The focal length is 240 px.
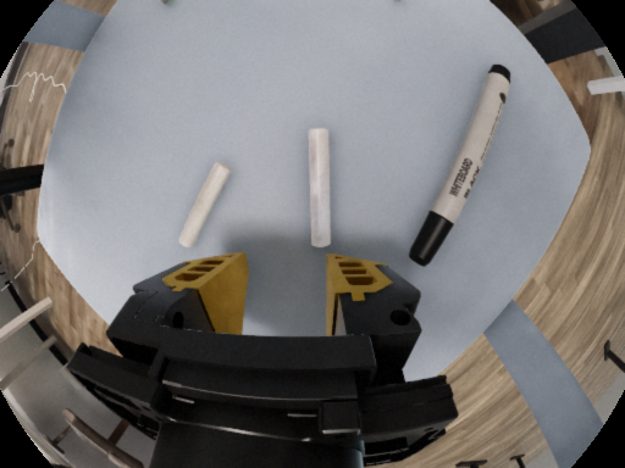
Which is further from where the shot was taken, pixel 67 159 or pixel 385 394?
pixel 67 159

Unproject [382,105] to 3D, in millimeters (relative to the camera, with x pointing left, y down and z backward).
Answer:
(-38, -71, -115)

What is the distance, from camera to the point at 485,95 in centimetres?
9.9

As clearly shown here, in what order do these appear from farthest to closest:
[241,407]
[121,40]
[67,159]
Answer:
1. [67,159]
2. [121,40]
3. [241,407]

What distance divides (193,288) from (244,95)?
0.106 meters

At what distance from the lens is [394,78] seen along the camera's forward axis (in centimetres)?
11.0

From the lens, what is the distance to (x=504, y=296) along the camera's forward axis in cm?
14.4

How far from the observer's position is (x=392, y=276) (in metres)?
0.084

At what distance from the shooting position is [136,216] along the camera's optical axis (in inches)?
5.43

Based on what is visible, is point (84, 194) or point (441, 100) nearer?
point (441, 100)

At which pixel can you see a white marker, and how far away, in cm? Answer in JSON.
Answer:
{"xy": [491, 113], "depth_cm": 9.8}

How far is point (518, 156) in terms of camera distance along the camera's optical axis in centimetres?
11.6

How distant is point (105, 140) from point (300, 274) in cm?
17.7

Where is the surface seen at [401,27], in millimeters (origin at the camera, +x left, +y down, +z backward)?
(-53, -124, -100)

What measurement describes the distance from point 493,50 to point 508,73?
0.028m

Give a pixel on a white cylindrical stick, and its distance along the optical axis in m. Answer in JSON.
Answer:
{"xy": [319, 185], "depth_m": 0.120}

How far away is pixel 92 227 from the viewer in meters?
0.142

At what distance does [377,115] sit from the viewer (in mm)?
117

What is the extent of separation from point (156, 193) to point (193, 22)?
120 mm
